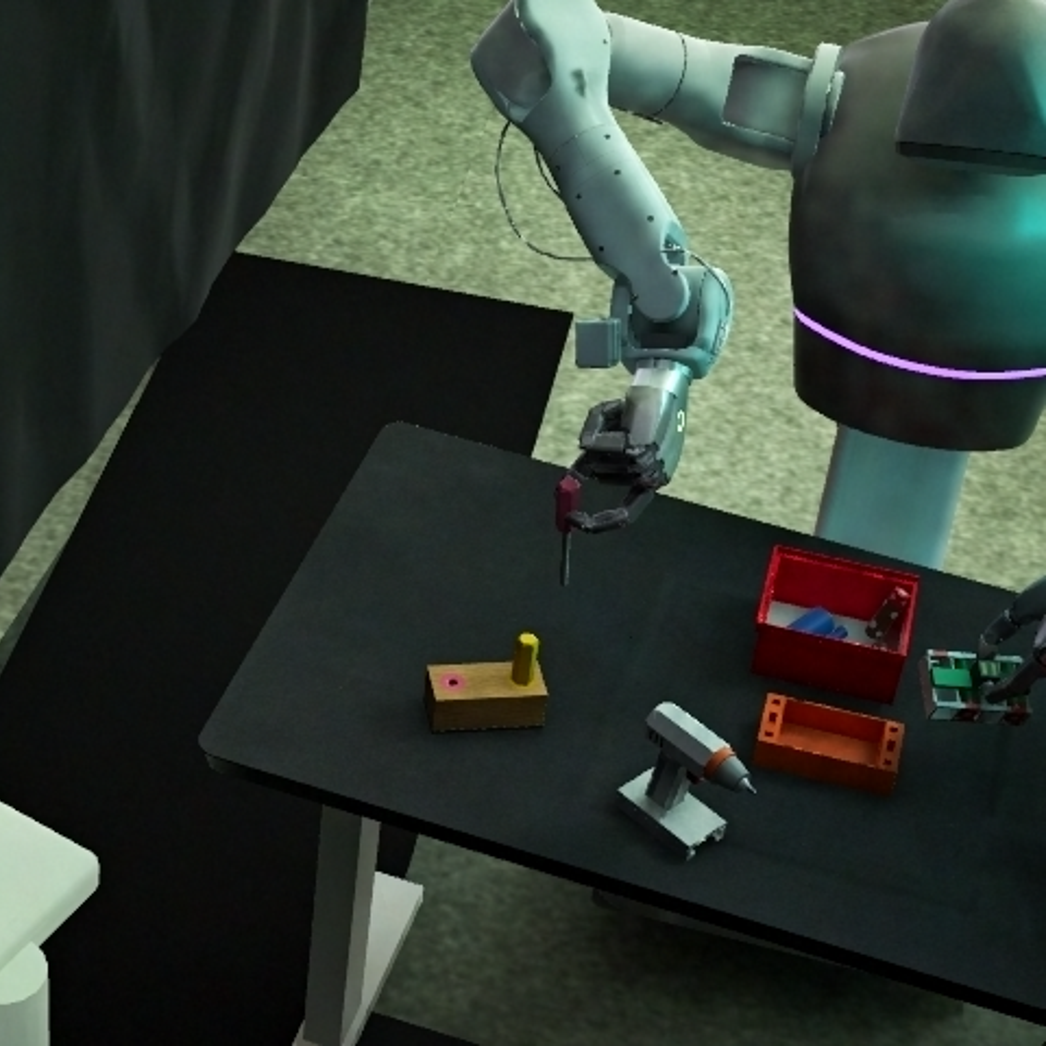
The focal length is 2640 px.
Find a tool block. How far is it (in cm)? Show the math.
Location: (511, 702)
Opposite edges: (423, 700), (546, 694)
Apparent span = sqrt((546 - 423)^2 + (700 - 694)^2) = 123 px
Physical span: about 12.8 cm
Distance from the camera = focal length * physical span / apparent span = 2640 * 12.8 / 123 = 274.7 cm
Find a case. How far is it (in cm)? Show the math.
Location: (872, 768)
Opposite edges: (761, 728), (897, 760)
Apparent span = sqrt((897 - 761)^2 + (760 - 728)^2) = 140 px
Physical span: about 13.8 cm
Distance from the camera = focal length * physical span / apparent span = 2640 * 13.8 / 140 = 260.2 cm
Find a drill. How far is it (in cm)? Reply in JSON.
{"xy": [665, 820], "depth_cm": 260.1}
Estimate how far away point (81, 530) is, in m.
4.10
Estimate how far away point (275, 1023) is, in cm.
335.8
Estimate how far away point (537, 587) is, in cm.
289.9
